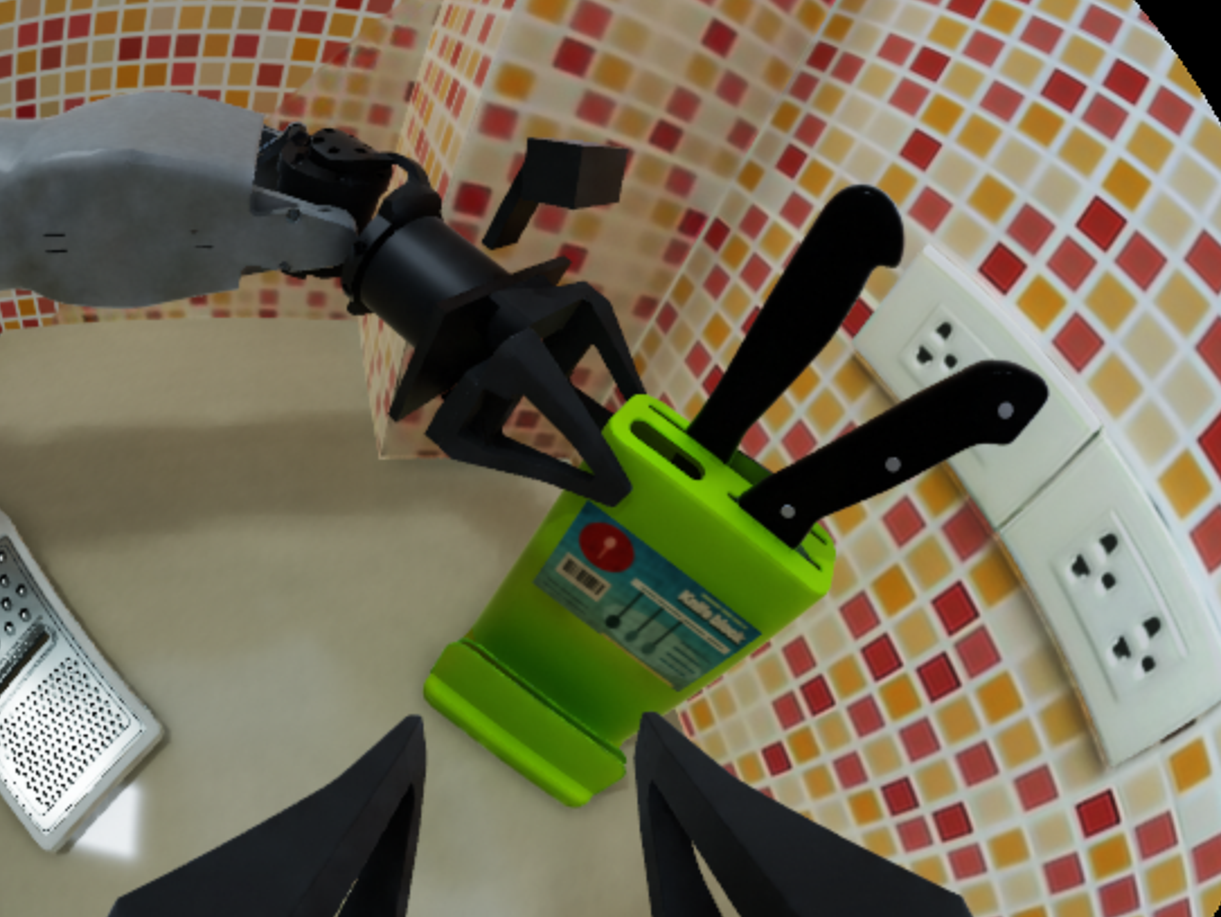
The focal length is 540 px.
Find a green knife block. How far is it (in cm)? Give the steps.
Position in the image: (580, 625)
Endpoints: (529, 540), (711, 682)
Apparent size = sqrt((711 - 529)^2 + (682 - 540)^2) = 231 px
True size ≈ 12.0 cm
Depth = focal length * true size / apparent size = 540 * 12.0 / 231 = 28.1 cm
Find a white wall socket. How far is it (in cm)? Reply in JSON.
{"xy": [1086, 593], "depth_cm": 13.4}
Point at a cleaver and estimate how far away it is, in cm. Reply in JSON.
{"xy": [821, 307], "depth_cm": 16.8}
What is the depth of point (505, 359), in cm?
19.1
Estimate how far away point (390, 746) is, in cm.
8.8
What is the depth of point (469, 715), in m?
0.323
